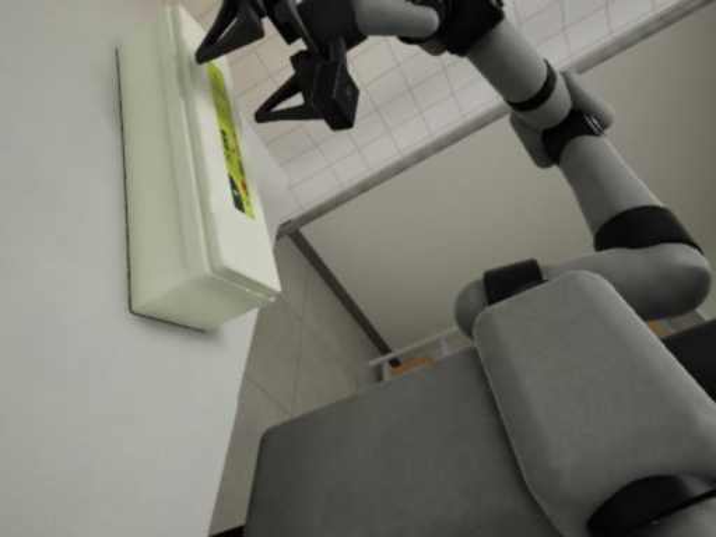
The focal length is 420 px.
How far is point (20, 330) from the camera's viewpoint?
250 millimetres

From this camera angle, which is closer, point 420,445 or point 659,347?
point 659,347

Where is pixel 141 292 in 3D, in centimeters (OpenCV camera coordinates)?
(-16.7, 1.9, 32.9)

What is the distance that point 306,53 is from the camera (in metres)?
0.397

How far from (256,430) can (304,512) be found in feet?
4.229

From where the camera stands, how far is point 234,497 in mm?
1336

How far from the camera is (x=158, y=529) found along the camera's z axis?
272mm

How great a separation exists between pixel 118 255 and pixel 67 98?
0.153m

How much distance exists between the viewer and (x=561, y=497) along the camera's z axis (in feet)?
0.913

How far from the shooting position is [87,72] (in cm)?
41.3

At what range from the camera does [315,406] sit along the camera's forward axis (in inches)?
80.35

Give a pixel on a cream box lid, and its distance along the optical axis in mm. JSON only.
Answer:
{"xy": [193, 91], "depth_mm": 392}

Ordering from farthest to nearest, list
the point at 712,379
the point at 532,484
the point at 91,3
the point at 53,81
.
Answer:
the point at 91,3, the point at 53,81, the point at 712,379, the point at 532,484

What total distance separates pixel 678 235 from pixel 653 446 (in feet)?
0.858

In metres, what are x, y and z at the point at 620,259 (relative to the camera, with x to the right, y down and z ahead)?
(0.269, -0.009, 0.436)

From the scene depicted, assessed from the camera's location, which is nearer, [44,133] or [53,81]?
[44,133]

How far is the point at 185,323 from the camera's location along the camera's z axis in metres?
0.370

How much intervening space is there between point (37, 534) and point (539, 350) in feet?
1.133
